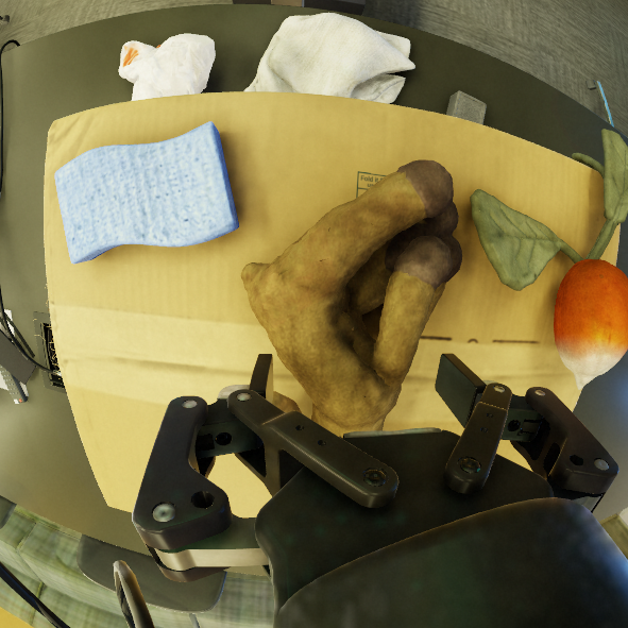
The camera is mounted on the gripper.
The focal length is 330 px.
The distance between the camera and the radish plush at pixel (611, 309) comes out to 5.7 inches.
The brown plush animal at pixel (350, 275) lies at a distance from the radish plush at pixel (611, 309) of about 6.6 inches.
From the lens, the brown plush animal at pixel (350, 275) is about 6.0 inches away.
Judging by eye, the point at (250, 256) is 7.5 inches from the camera.
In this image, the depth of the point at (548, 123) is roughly 15.7 inches.
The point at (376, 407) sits 6.1 inches from the camera.
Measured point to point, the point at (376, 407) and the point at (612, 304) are 6.4 inches apart.
